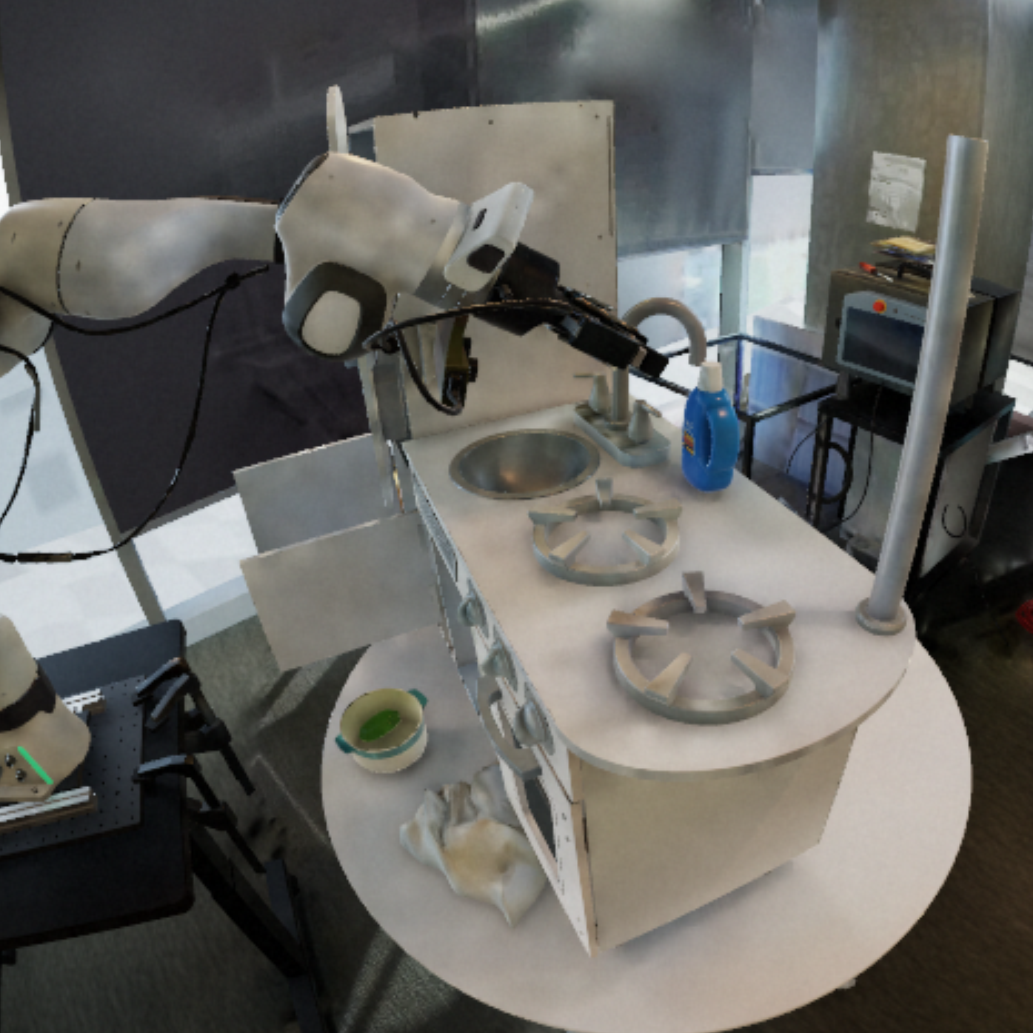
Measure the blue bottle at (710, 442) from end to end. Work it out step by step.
Real size ≈ 9.8 cm
Edges: (710, 393), (710, 493)
Size in pixels = 493 − 393 = 100 px
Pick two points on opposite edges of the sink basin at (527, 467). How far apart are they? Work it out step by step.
Real size ≈ 16.5 cm
Edges: (448, 464), (599, 464)
Size in pixels = 599 − 448 = 151 px
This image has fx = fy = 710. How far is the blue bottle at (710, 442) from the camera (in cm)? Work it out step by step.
Depth = focal length × real size / size in pixels = 710 × 9.8 / 100 = 69.6 cm
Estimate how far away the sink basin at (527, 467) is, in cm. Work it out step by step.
Depth = focal length × real size / size in pixels = 710 × 16.5 / 151 = 77.6 cm
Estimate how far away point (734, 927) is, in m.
0.756
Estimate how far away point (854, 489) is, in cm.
235.7
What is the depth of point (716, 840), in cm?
64.1
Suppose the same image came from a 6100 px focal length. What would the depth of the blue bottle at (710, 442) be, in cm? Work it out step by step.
Depth = focal length × real size / size in pixels = 6100 × 9.8 / 100 = 597.8 cm
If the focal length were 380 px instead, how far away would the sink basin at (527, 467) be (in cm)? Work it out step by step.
Depth = focal length × real size / size in pixels = 380 × 16.5 / 151 = 41.5 cm
